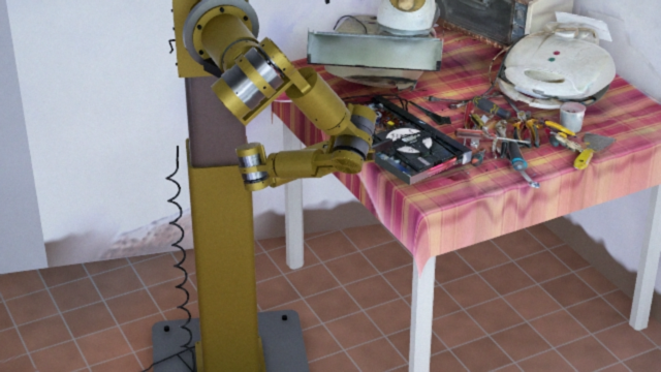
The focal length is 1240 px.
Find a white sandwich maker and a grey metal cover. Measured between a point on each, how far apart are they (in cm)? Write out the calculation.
White sandwich maker: at (533, 83), depth ≈ 337.5 cm
Grey metal cover: at (395, 51), depth ≈ 348.0 cm
Offset across the image ≈ 38.5 cm
Depth offset = 348.0 - 337.5 = 10.5 cm
Distance = √(offset across the image² + depth offset²) = √(38.5² + 10.5²) = 39.9 cm
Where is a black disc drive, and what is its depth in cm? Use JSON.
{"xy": [411, 138], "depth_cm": 320.2}
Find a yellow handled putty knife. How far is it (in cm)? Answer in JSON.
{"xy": [593, 143], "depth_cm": 327.7}
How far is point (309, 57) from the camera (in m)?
3.40
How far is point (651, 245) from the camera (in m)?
3.57
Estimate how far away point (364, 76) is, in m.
3.48
